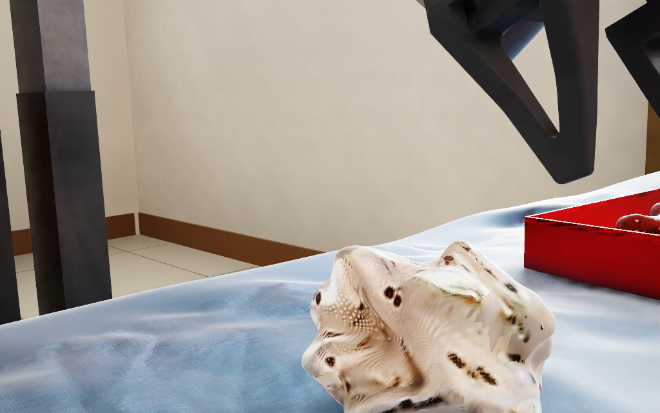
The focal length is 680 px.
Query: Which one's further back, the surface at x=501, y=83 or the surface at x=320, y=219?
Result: surface at x=320, y=219
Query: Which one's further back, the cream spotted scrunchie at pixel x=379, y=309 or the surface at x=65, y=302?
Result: surface at x=65, y=302
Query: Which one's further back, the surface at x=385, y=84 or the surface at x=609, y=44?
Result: surface at x=385, y=84
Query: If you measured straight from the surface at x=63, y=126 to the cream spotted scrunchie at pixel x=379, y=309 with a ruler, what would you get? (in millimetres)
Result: 528
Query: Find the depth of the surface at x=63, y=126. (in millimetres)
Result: 667
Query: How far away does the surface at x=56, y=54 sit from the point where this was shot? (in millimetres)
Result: 658
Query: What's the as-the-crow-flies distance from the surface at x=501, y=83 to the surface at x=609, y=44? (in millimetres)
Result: 1323
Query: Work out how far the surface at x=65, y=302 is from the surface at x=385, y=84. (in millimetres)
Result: 1340
